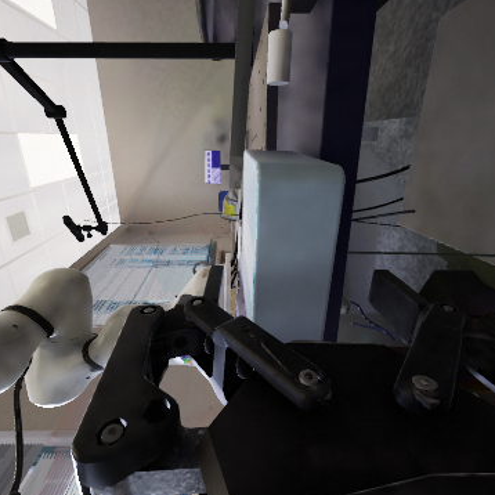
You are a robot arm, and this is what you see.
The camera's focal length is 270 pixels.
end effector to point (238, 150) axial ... 42.9 centimeters
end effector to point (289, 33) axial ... 5.6 centimeters
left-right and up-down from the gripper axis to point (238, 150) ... left 3.0 centimeters / up 6.5 centimeters
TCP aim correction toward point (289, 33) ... left 0.1 centimeters / up 14.2 centimeters
